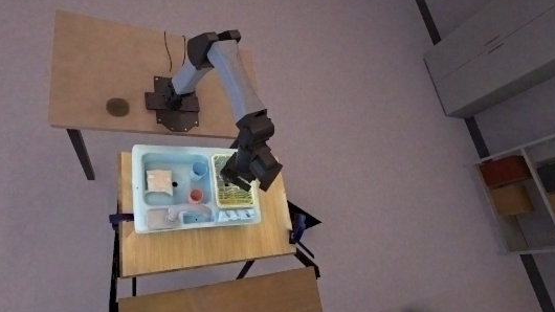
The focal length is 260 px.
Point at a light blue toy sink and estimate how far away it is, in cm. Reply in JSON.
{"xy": [164, 206], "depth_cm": 76.7}
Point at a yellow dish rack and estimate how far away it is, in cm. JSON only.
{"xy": [230, 202], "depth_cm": 88.9}
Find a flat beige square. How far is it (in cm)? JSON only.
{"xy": [157, 182], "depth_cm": 82.0}
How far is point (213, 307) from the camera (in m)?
0.739
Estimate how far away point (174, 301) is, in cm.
70.6
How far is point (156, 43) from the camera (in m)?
1.076
